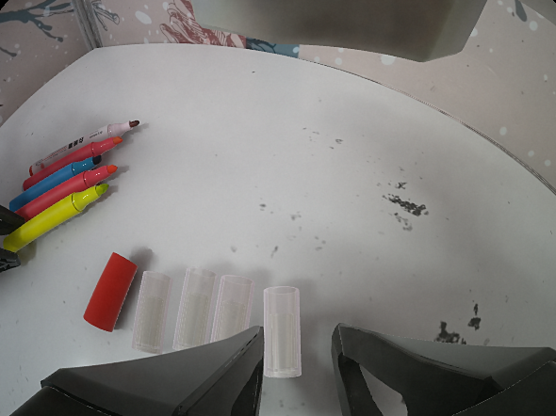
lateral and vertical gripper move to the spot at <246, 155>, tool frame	left 0.029 m; up 0.086 m
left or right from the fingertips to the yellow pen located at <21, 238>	left
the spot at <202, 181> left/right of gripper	left
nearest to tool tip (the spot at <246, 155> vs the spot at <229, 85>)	spot at <246, 155>
